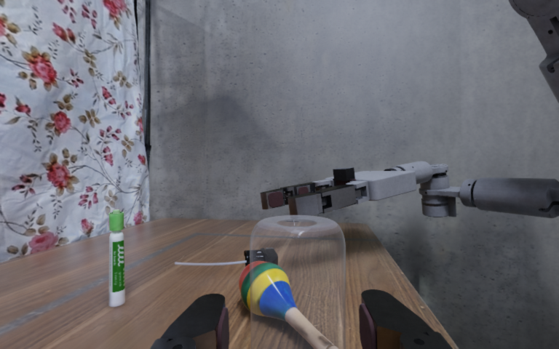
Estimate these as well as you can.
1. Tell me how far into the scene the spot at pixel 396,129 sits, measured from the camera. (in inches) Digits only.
34.1
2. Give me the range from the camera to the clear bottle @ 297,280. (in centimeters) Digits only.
14.1
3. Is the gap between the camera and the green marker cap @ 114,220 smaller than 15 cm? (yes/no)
No.
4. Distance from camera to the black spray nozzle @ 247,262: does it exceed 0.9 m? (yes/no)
No.
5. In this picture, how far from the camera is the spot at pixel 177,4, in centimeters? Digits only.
101.3
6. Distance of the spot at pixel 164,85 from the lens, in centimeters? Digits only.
102.2
